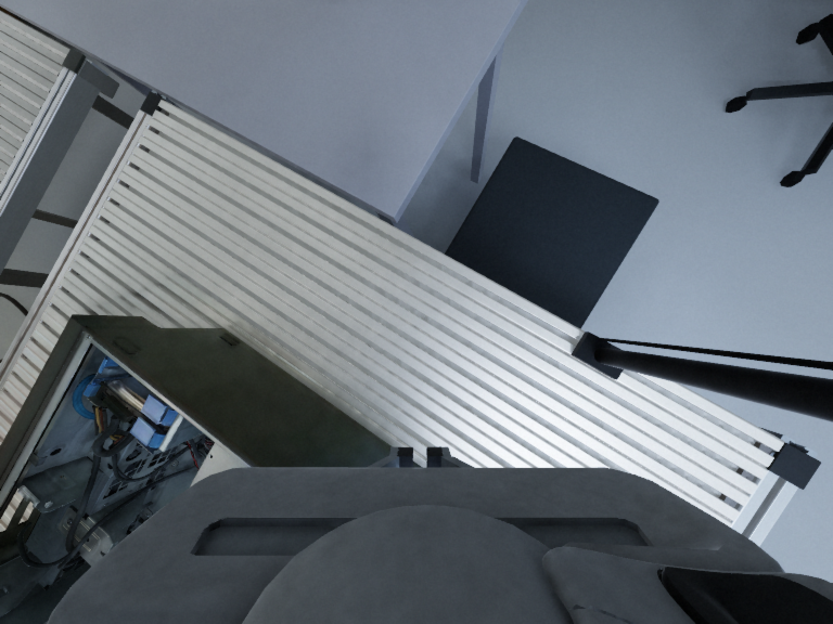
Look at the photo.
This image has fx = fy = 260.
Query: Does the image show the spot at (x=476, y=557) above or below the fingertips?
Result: Below.
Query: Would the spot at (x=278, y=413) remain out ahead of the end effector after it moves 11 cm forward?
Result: Yep.
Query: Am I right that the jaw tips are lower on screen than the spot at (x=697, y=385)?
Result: Yep.
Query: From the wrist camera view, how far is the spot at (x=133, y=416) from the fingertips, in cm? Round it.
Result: Approximately 33 cm.
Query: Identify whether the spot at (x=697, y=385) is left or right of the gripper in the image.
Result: Right.
